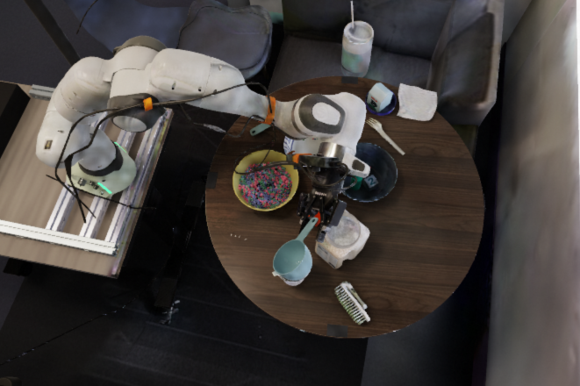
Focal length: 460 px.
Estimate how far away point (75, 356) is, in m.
2.121
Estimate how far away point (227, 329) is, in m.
2.160
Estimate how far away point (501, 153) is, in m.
2.315
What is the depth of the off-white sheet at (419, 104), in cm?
138.0
